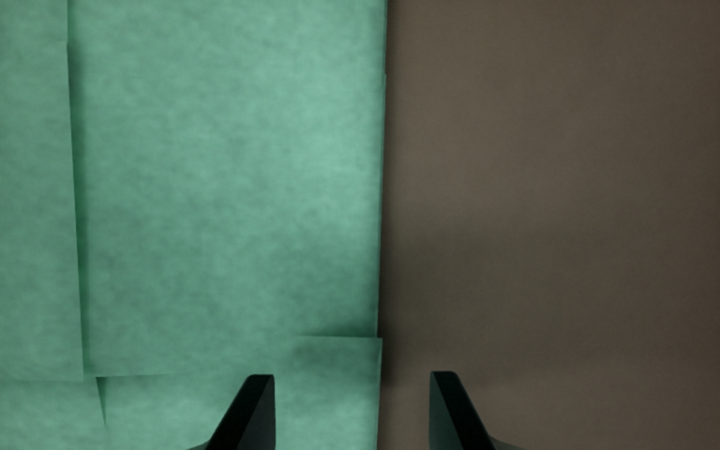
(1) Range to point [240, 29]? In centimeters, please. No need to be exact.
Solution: The camera is 10 cm from point [240, 29].
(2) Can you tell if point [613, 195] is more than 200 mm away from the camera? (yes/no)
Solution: No
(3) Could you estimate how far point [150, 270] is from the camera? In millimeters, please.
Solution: The depth is 98 mm.
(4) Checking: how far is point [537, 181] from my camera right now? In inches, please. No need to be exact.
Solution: I'd estimate 4 in.
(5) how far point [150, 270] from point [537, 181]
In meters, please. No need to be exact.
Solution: Looks like 0.11 m.
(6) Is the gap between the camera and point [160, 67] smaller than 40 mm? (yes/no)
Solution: No
